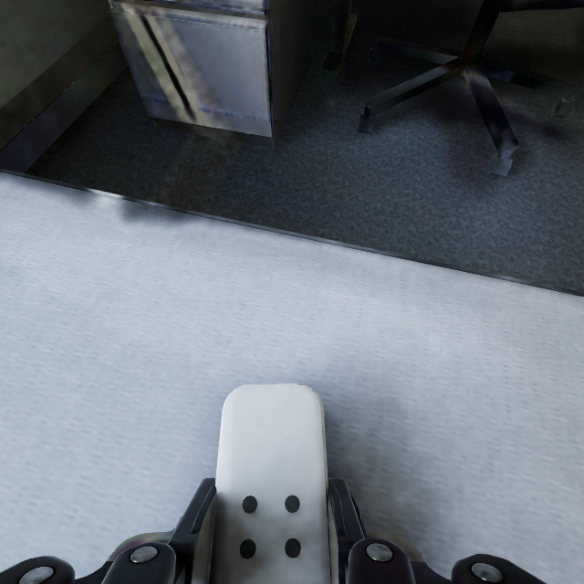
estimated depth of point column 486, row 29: 89.9 cm
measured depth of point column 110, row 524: 12.1 cm
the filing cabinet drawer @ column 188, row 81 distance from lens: 87.1 cm
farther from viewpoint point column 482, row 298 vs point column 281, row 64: point column 281, row 64
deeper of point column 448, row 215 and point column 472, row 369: point column 448, row 215
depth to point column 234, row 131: 97.6 cm
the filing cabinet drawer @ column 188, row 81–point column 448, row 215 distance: 75.0 cm
